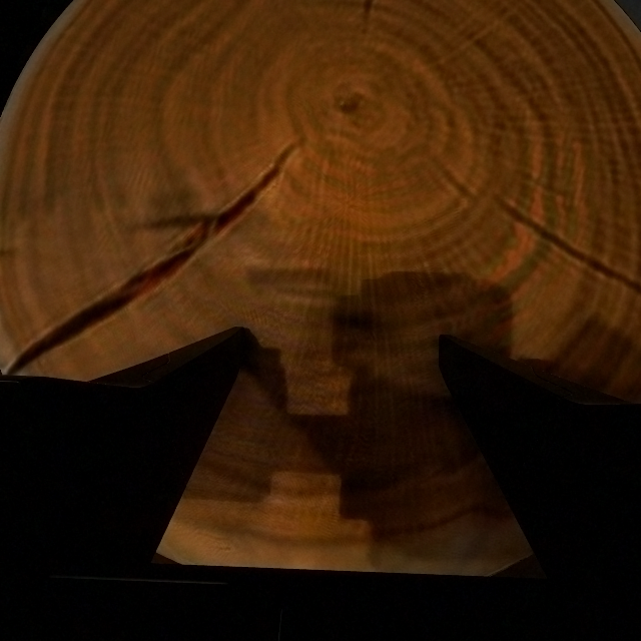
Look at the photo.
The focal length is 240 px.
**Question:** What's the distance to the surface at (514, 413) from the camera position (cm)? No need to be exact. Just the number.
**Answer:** 7

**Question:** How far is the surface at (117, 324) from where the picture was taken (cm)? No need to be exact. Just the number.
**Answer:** 11

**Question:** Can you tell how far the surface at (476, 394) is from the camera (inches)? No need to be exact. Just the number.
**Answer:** 3

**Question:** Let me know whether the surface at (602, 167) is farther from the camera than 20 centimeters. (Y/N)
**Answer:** N

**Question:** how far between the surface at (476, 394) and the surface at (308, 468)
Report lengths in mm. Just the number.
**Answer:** 72

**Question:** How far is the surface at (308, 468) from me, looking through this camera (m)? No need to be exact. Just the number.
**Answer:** 0.10

